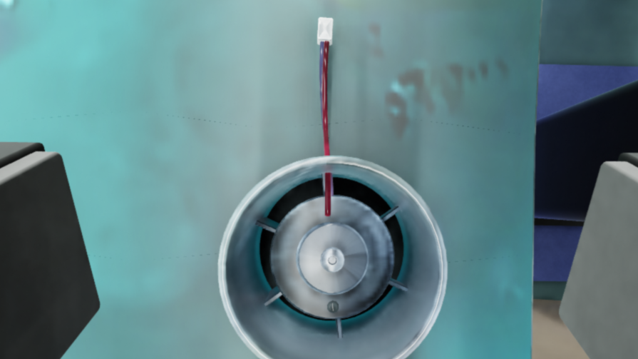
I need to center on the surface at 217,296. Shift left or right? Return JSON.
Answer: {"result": "left"}
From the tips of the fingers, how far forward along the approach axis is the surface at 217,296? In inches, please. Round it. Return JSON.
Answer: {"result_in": 3}
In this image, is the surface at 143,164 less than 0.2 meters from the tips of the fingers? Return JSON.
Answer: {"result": true}
